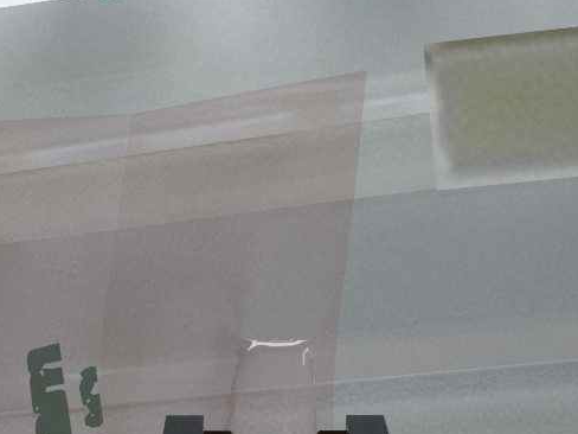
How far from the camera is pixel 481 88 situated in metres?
0.19

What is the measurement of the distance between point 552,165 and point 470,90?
20mm

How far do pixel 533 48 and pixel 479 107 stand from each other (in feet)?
0.05

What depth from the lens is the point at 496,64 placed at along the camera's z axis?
186 mm

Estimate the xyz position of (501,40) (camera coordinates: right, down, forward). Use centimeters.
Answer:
(3.8, -3.2, 18.7)

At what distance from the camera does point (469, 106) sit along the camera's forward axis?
0.19 m

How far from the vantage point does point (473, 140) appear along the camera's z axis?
184mm

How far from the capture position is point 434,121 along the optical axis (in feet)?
0.61

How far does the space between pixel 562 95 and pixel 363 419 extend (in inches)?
3.89

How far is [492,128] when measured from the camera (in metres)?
0.18

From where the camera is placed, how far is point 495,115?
18.5 cm

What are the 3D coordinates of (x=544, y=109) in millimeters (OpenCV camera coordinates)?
(45, -19, 183)

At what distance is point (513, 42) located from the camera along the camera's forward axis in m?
0.19

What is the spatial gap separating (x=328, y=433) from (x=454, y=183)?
0.294 ft

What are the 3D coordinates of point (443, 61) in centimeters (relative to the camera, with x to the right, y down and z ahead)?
(2.8, -2.8, 18.8)

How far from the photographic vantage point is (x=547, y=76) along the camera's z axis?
184mm

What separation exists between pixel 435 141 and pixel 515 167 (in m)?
0.01
